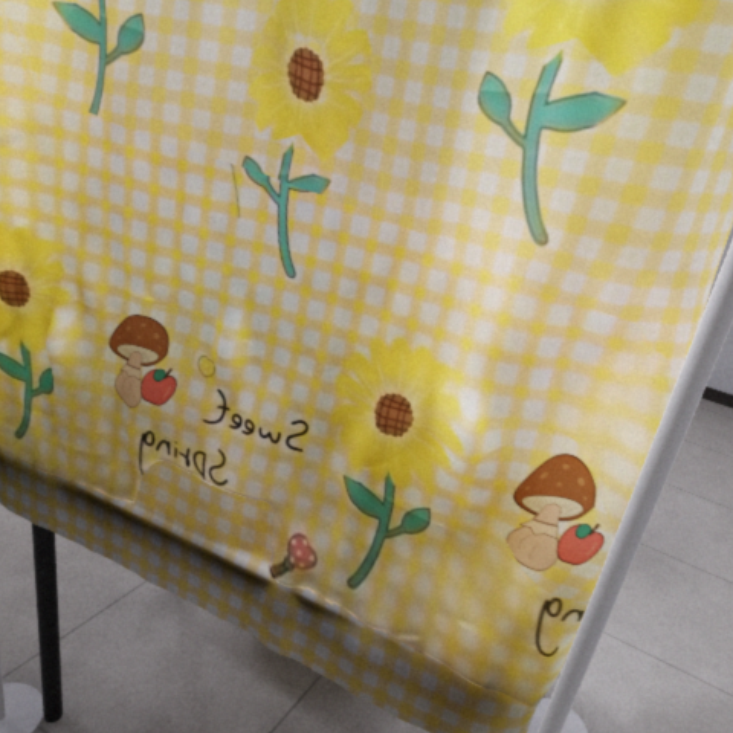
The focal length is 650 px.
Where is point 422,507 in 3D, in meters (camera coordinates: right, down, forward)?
(0.075, 0.190, 0.865)

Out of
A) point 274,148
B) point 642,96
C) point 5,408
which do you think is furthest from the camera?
point 5,408

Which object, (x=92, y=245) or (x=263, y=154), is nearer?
(x=263, y=154)

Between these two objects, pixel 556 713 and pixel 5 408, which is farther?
pixel 5 408

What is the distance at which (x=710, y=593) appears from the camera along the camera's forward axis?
7.489 feet

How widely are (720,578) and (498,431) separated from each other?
82.81 inches

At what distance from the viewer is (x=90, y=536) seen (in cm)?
113.5

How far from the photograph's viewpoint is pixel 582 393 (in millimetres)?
752

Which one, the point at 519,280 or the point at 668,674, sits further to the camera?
the point at 668,674

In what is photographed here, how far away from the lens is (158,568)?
107.9 cm

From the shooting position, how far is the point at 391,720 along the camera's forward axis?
162.1 cm

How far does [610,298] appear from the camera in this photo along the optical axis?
69.1 cm

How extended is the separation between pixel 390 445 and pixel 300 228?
310mm

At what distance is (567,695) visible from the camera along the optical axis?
2.407 feet

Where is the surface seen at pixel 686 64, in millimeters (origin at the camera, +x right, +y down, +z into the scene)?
(291, -274, 590)

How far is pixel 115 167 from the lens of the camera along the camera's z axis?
92.4 centimetres

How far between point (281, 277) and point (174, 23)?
332mm

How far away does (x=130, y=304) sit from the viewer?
0.986m

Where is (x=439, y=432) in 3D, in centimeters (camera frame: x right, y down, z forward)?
(9.2, 8.4, 81.8)

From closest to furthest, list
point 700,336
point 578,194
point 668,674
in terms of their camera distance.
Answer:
point 700,336 < point 578,194 < point 668,674

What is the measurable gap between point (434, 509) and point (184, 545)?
43.0 cm

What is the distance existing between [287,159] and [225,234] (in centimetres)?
13.6

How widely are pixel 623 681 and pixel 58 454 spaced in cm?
165.5
